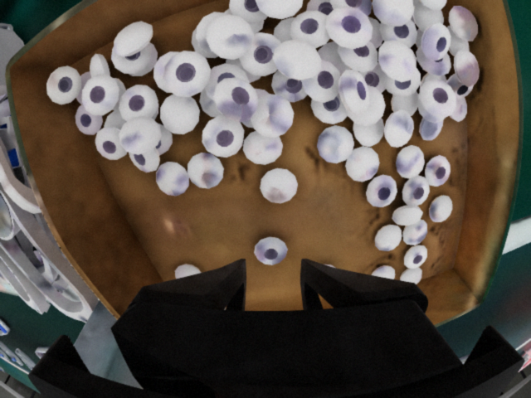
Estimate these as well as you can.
How much further along its pointing direction must the tool tip go to reach the level of the white round cap @ x=270, y=254, in mm?
16 mm
Would you say the spot at x=129, y=225 is left or right of the gripper?
left
L/R offset to the spot at x=392, y=172 from the tips, in mm?
right by 68 mm
Where's the spot at x=416, y=143 relative to the claw, left or right?
right
